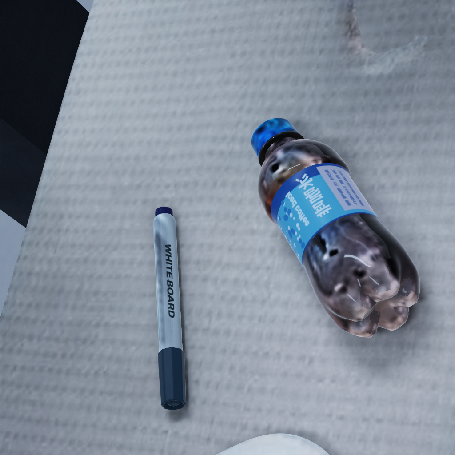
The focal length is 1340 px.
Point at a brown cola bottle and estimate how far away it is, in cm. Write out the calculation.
Pixel: (356, 282)
Opposite edges: (297, 257), (371, 208)
Span in pixels = √((371 - 297)² + (257 - 208)²) = 89 px
True span ≈ 5.1 cm
Distance from the camera = focal length · true span / span in pixels = 1340 · 5.1 / 89 = 76.8 cm
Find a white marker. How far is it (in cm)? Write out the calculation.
Pixel: (164, 290)
Opposite edges: (156, 279), (178, 278)
Span in pixels = √((178 - 156)² + (279 - 278)²) = 22 px
True span ≈ 1.4 cm
Distance from the camera = focal length · true span / span in pixels = 1340 · 1.4 / 22 = 85.3 cm
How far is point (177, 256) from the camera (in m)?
0.862
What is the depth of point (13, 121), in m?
1.110
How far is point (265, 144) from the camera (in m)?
0.815
